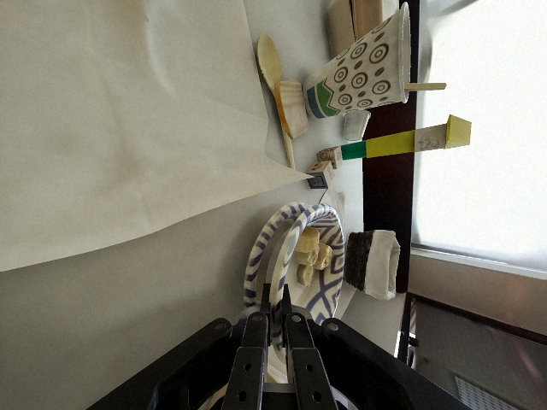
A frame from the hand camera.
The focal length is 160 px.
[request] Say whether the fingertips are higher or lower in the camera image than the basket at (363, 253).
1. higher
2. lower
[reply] 2.
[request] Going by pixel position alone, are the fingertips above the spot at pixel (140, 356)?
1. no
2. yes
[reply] 2.
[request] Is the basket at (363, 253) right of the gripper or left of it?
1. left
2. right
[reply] 2.
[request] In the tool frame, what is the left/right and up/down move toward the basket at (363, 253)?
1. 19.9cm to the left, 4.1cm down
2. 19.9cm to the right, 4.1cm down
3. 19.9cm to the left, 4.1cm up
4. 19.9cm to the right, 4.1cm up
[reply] 2.
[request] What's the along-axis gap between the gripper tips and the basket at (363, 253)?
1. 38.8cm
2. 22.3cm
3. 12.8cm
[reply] 2.
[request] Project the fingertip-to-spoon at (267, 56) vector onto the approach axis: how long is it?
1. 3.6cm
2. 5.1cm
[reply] 2.
